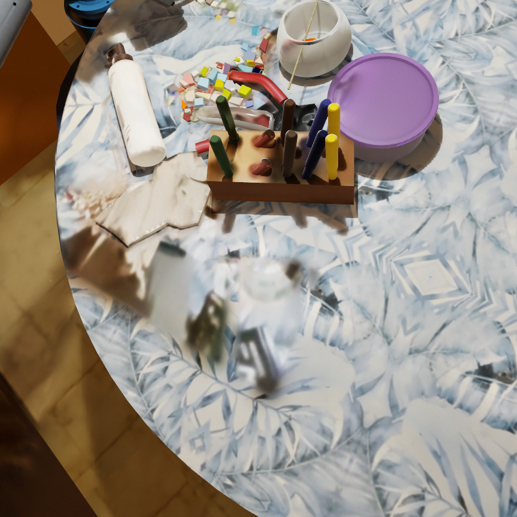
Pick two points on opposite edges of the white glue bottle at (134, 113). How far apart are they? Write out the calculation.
Real span ≈ 5.6 cm
Opposite edges: (118, 118), (152, 108)
Apparent span = √((152 − 118)² + (118 − 108)²) = 35 px
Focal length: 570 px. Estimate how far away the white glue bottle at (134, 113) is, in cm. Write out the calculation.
Distance from the camera = focal length × real span ÷ apparent span = 570 × 5.6 ÷ 35 = 91.2 cm
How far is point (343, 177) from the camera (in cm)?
75.9
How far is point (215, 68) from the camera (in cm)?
92.4
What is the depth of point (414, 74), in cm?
79.2
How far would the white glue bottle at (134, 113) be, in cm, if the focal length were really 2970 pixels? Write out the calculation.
Distance from the camera = focal length × real span ÷ apparent span = 2970 × 5.6 ÷ 35 = 475.2 cm
